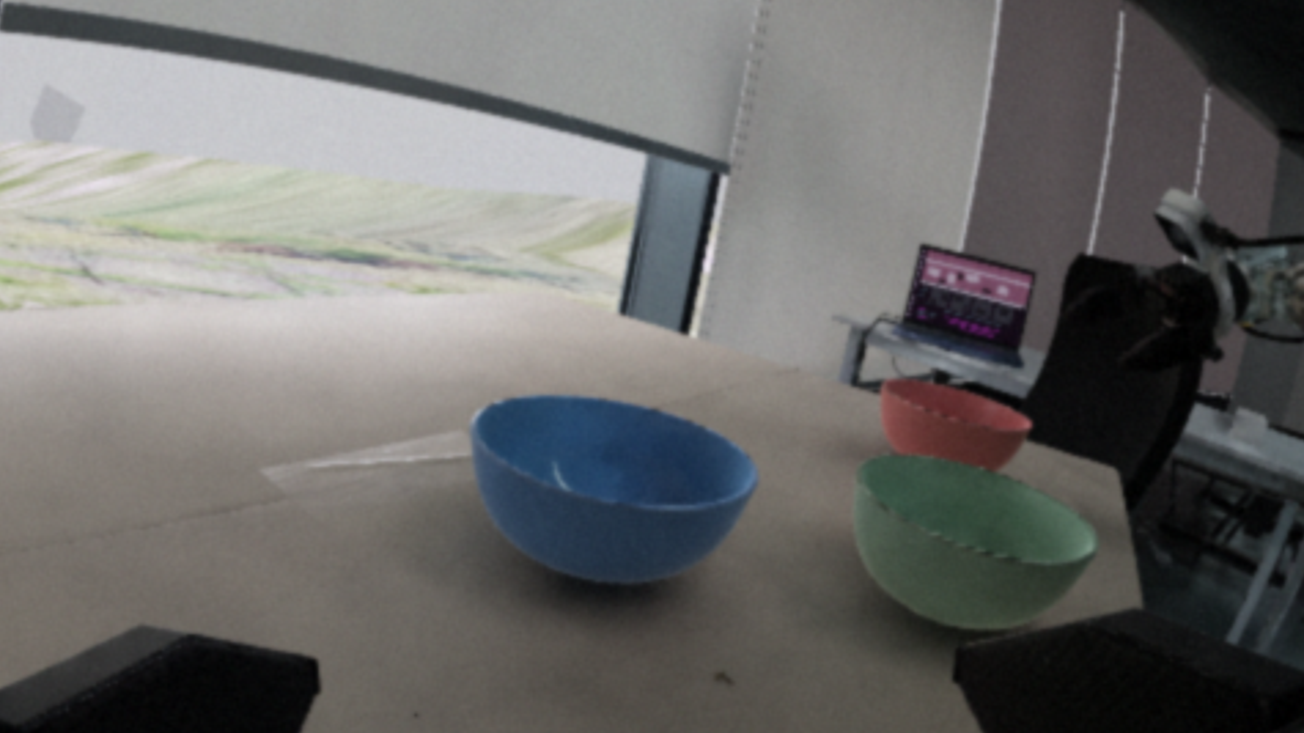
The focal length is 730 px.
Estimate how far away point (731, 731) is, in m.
0.224
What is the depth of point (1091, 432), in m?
1.039
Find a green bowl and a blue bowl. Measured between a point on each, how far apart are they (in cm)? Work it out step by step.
Green bowl: at (959, 520), depth: about 38.0 cm
Blue bowl: at (616, 525), depth: about 26.7 cm
Difference in the image plane: about 20.3 cm
Depth difference = 38.0 - 26.7 = 11.3 cm
Total distance = sqrt(difference in the image plane^2 + depth difference^2) = sqrt(20.3^2 + 11.3^2) = 23.2 cm
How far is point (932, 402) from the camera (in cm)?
61.1
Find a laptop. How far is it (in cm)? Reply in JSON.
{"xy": [995, 355], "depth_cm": 162.3}
